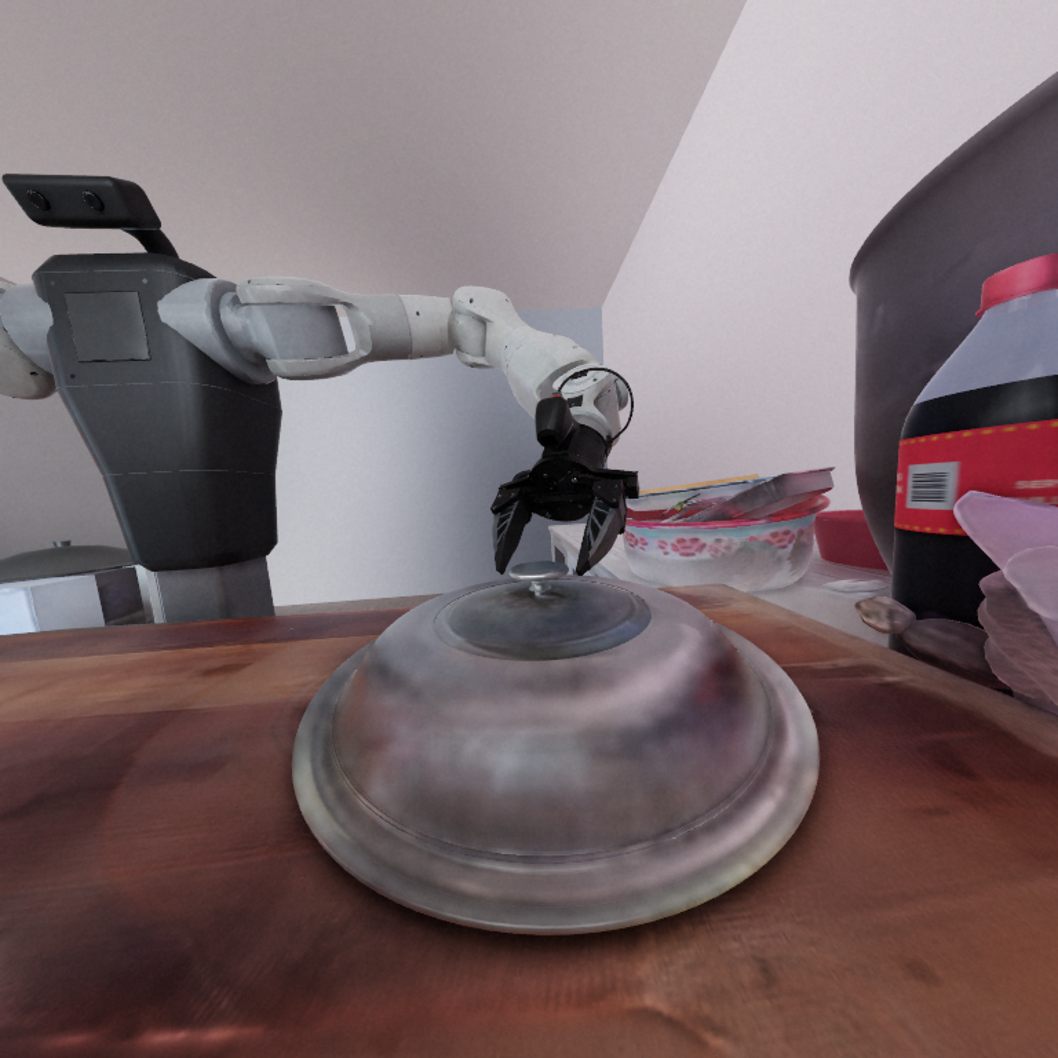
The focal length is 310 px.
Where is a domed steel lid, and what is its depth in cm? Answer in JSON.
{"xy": [502, 756], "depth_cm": 13.6}
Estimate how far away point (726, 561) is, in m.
0.557
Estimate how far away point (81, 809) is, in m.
0.158
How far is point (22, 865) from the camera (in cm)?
13.3
